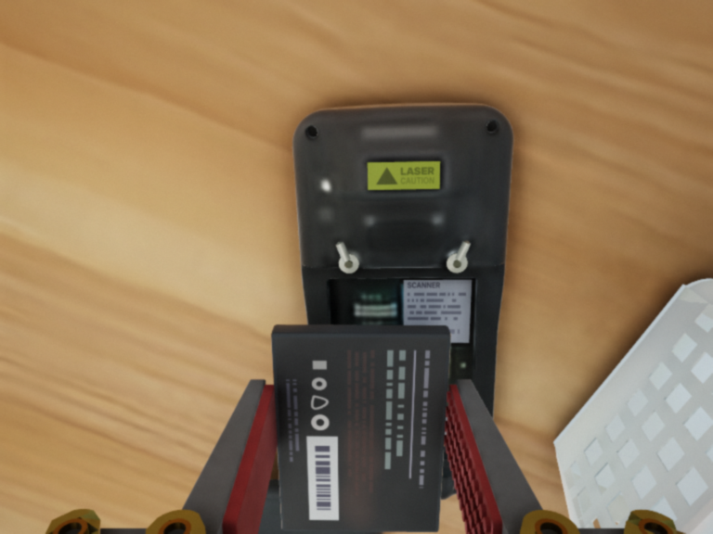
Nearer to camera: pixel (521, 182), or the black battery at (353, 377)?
black battery at (353, 377)
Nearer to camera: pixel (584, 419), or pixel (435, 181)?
pixel (435, 181)
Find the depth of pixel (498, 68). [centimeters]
18.4
